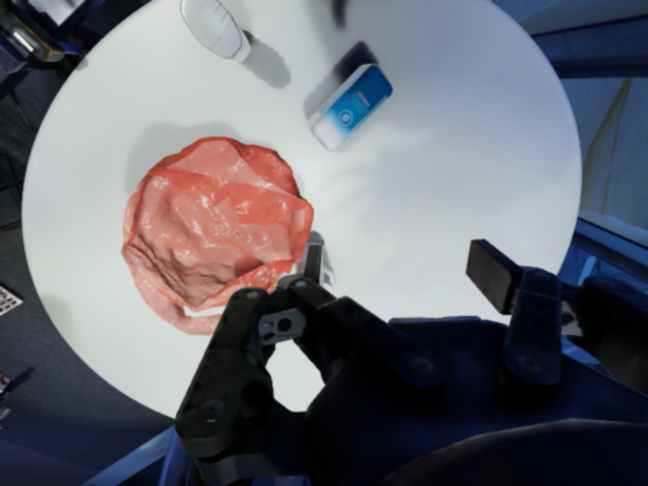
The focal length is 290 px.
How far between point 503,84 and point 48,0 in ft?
1.70

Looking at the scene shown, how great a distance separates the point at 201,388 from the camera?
7.3cm

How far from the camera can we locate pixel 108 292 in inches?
17.79

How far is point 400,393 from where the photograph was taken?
2.80 inches

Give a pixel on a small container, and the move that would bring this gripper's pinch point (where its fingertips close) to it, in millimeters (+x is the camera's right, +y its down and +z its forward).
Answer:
(327, 123), offset (-35, -136, 152)

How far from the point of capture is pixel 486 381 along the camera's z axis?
74 mm

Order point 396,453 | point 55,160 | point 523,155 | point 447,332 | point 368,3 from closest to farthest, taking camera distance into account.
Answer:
point 396,453
point 447,332
point 368,3
point 55,160
point 523,155

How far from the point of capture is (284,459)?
0.07 meters

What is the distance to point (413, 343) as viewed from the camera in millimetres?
78

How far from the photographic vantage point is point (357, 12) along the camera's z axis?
12.79 inches

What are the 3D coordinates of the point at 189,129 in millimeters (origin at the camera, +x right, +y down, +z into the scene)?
(-163, -138, 357)

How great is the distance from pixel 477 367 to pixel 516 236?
0.54 meters

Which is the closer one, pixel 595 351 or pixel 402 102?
pixel 595 351

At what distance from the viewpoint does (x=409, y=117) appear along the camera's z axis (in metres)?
0.39

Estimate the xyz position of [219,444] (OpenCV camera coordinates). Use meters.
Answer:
(-0.023, 0.043, 0.063)

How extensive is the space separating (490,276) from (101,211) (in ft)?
1.49

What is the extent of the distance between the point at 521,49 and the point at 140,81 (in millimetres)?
458

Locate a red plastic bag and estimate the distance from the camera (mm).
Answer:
(214,226), 422 mm

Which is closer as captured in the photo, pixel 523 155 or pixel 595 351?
pixel 595 351
